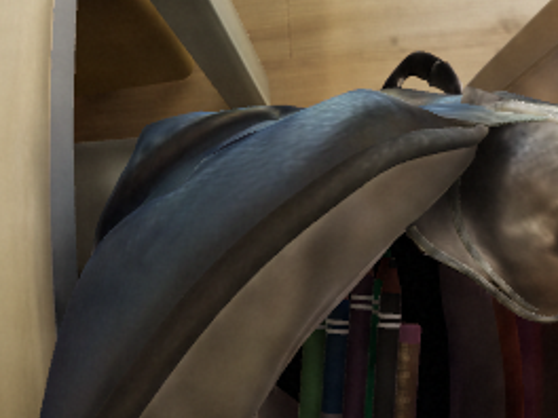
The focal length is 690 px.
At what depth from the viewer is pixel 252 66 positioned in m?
0.831

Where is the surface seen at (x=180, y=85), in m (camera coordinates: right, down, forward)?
(-0.146, -0.180, 1.000)

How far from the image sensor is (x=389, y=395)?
215mm

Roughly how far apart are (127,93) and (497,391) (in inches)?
34.40

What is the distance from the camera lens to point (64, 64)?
10.86 inches

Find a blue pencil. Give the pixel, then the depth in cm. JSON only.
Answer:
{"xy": [337, 338], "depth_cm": 22.5}

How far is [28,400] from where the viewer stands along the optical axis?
0.191 m

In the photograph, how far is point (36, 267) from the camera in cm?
20.2

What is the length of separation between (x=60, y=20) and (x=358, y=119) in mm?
206

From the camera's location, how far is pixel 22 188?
0.658 feet

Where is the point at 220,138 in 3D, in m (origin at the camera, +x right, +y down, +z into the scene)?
(-0.022, -0.026, 0.258)

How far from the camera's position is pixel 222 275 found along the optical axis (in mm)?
95

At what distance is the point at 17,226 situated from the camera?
0.649 ft
